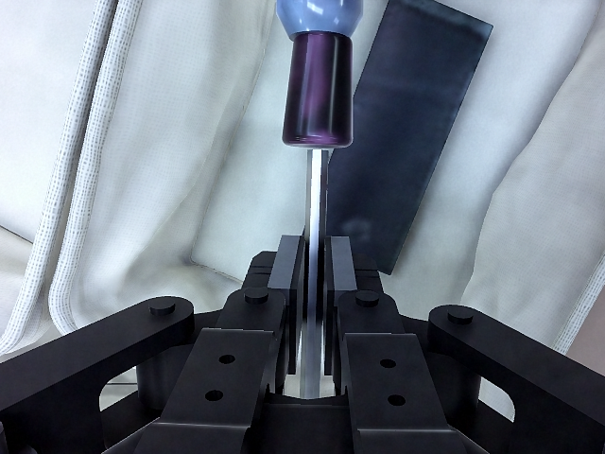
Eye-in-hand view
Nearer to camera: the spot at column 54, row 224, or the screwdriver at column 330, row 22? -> The screwdriver at column 330, row 22
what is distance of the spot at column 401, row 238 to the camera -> 13.0 inches
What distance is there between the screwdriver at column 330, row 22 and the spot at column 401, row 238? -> 8.1 inches
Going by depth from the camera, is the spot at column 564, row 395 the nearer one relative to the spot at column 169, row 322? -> Yes
